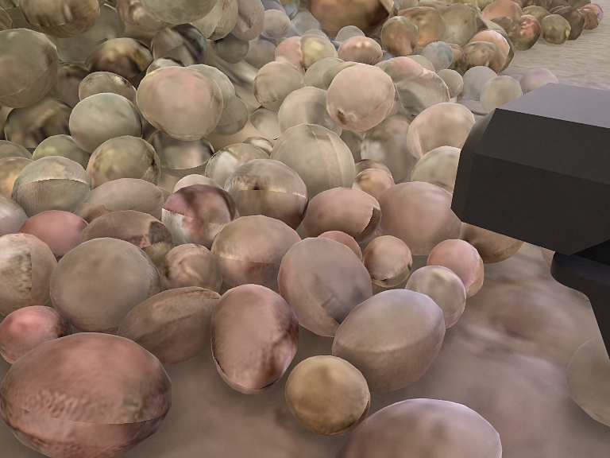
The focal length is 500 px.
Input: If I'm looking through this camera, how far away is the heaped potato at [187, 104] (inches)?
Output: 13.4
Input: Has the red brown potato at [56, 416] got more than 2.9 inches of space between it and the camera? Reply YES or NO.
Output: YES
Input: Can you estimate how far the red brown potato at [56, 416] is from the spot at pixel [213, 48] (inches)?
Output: 16.2
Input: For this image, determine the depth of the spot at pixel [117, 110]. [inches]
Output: 14.6
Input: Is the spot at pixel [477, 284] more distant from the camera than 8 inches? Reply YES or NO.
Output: YES
